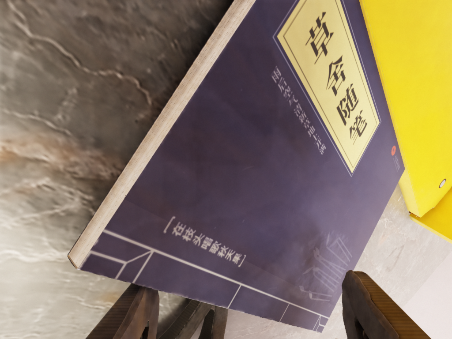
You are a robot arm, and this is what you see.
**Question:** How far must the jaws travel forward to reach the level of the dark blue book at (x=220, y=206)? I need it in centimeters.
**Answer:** 1.7

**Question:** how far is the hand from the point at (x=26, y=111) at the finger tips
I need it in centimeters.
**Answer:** 8.4

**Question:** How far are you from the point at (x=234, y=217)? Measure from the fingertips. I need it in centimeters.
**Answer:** 2.4

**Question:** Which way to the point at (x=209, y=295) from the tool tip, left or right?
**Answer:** left

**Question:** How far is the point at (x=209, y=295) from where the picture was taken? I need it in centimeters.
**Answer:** 11.1

